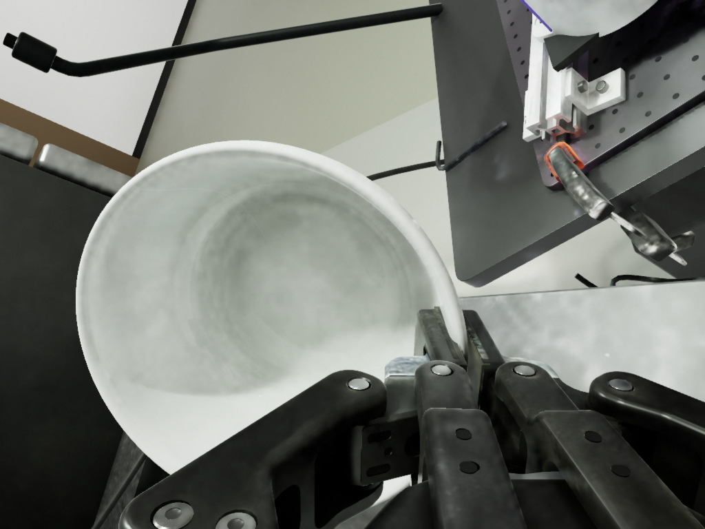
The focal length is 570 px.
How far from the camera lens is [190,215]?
190 millimetres

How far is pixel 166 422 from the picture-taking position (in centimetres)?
19.0

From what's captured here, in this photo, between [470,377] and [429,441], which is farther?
[470,377]

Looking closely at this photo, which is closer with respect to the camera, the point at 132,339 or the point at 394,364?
the point at 394,364

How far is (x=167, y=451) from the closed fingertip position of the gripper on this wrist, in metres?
0.10

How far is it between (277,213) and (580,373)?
260mm

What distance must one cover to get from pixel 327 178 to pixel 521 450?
98 mm

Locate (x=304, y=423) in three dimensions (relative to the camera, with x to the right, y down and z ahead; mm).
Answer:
(-9, 29, 105)

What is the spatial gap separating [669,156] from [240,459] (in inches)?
20.33

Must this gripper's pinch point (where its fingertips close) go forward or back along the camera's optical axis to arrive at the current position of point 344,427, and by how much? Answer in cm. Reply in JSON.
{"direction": "back", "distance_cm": 6.1}

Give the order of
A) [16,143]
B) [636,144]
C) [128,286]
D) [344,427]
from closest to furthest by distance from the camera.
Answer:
1. [344,427]
2. [128,286]
3. [636,144]
4. [16,143]

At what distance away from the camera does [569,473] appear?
0.09m

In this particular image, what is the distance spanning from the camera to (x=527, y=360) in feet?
0.47

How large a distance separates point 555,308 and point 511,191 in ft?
0.88

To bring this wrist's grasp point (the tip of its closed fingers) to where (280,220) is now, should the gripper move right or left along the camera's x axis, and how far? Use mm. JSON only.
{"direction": "left", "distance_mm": 53}

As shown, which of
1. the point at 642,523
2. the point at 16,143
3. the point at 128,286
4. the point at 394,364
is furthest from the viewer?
the point at 16,143

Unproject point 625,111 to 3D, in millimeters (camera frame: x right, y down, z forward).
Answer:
(258, -144, 537)

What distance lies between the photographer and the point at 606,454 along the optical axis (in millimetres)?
91

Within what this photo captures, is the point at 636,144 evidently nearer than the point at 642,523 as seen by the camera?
No

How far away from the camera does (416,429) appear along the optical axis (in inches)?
4.75

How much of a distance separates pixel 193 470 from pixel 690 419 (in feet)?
0.30

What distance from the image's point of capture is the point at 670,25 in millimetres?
530

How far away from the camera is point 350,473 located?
0.12m

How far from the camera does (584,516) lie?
8.7cm

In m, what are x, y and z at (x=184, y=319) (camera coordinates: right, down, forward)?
(-0.061, 0.020, 0.207)

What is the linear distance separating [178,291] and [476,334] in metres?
0.11

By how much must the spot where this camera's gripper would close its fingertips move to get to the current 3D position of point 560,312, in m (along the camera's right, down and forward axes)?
(0.116, 0.010, 0.224)
